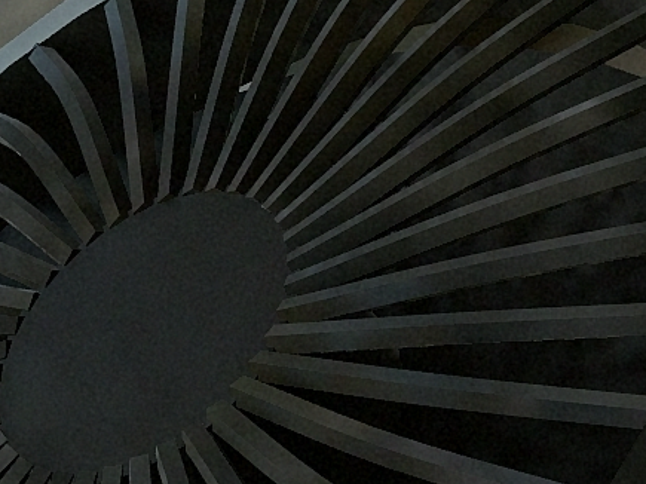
- Depth reading at pixel column 324, row 428? Round it.
- 52 centimeters
- Camera-to-pixel column 530, row 312 range? Round it.
- 51 centimeters
- Distance from camera to pixel column 21, row 187: does it exceed 33 centimeters?
- yes
